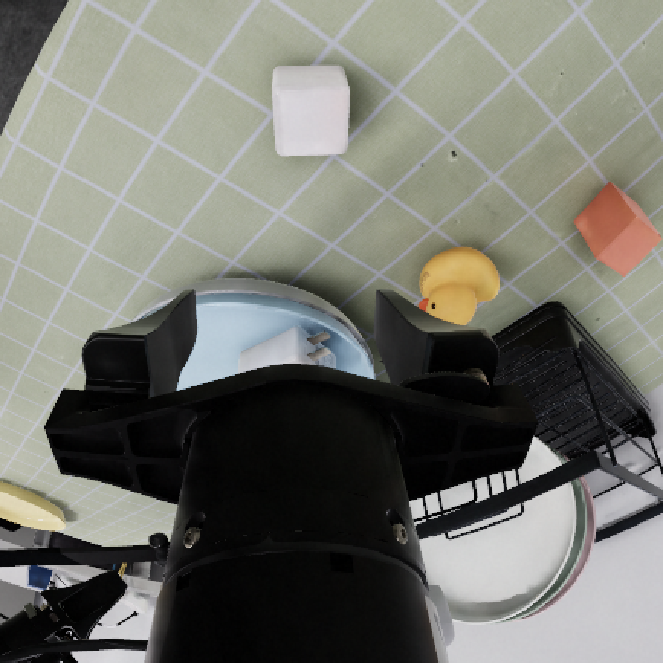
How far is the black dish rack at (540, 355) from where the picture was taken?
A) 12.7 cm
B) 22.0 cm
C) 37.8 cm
C
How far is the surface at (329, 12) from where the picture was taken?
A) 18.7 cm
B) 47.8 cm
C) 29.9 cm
A
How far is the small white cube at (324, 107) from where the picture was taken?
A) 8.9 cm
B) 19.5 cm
B
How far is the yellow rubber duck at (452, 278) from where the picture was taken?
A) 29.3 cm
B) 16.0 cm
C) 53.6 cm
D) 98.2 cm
A
